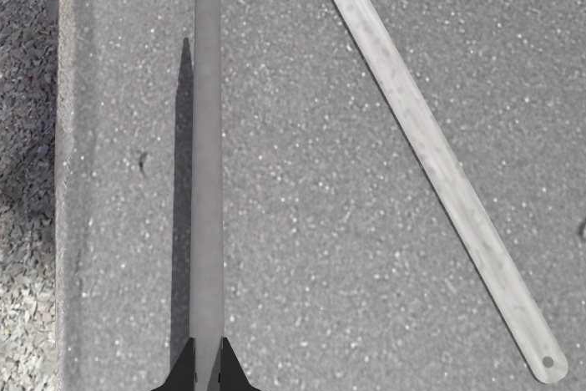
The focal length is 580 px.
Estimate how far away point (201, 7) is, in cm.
18.2
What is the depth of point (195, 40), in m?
0.182
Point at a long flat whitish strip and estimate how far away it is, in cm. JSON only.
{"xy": [393, 83], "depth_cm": 23.1}
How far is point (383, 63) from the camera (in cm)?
23.2
